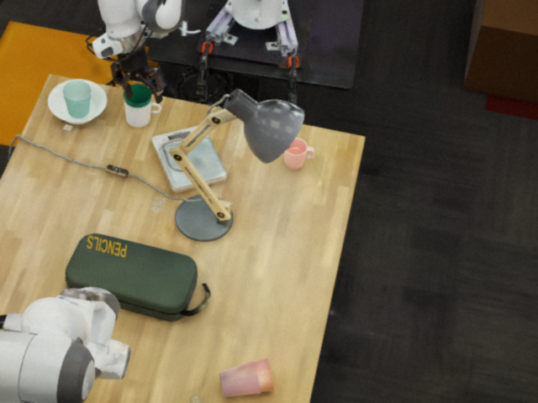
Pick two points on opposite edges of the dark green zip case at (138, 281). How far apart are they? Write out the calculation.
True span ~ 16.9 cm
Edges: (130, 311), (148, 245)
Span in pixels = sqrt((148 - 130)**2 + (311 - 245)**2) = 68 px
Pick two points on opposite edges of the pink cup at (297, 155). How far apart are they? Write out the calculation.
True span ~ 8.2 cm
Edges: (288, 167), (307, 144)
Span in pixels = sqrt((307 - 288)**2 + (167 - 144)**2) = 30 px
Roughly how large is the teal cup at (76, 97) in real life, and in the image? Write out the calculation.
True span ~ 10.4 cm
Edges: (76, 79), (76, 118)
Span in pixels = 118 - 79 = 39 px
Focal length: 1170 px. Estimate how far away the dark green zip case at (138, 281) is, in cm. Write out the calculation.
Distance from the camera = focal length * true span / span in pixels = 1170 * 16.9 / 68 = 290.8 cm
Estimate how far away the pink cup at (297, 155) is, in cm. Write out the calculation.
Distance from the camera = focal length * true span / span in pixels = 1170 * 8.2 / 30 = 319.8 cm
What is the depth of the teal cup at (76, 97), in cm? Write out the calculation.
Distance from the camera = focal length * true span / span in pixels = 1170 * 10.4 / 39 = 312.0 cm
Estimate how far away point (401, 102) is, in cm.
433.7
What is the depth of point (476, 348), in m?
3.689
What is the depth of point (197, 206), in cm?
303.9
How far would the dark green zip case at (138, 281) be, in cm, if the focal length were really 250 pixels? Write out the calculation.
Distance from the camera = focal length * true span / span in pixels = 250 * 16.9 / 68 = 62.1 cm
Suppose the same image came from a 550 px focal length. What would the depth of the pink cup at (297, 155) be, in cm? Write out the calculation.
Distance from the camera = focal length * true span / span in pixels = 550 * 8.2 / 30 = 150.3 cm
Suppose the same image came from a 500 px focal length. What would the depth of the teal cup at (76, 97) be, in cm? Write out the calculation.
Distance from the camera = focal length * true span / span in pixels = 500 * 10.4 / 39 = 133.3 cm
